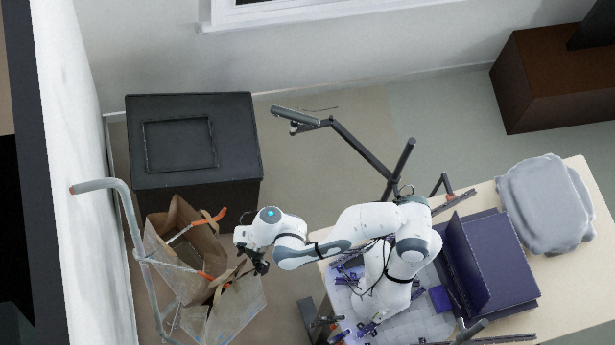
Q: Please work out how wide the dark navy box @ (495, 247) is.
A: The estimated width of the dark navy box @ (495, 247) is 0.3m.
